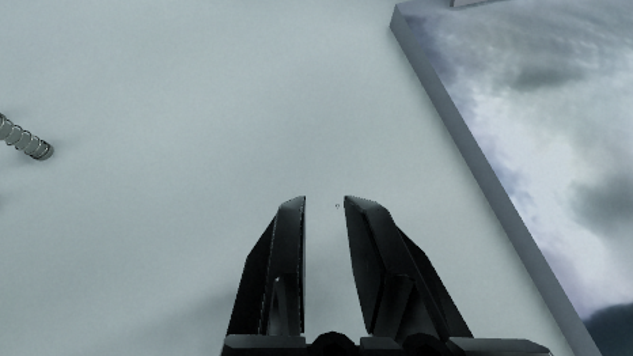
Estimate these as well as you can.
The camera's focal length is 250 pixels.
the surface at <175, 151> approach depth from the fingertips - 4 inches
the surface at <529, 299> side relative to gripper (left/right) - right
the surface at <463, 302> separation from fingertips - 5 inches
the surface at <175, 151> side relative to gripper (left/right) - left
